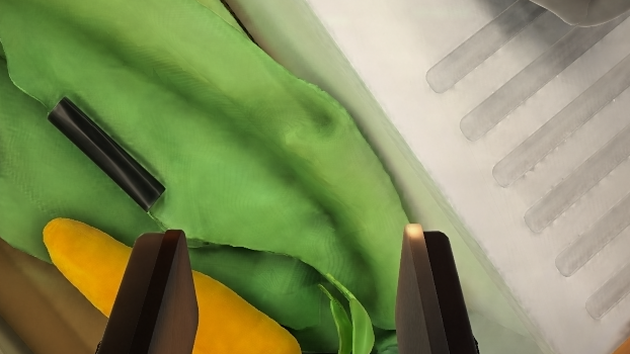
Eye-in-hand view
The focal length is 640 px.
fingertips to the orange-yellow toy vegetable at [233, 335] along approach axis ... 7.2 centimetres.
the orange-yellow toy vegetable at [233, 335] horizontal offset from tool tip ... 2.5 centimetres left.
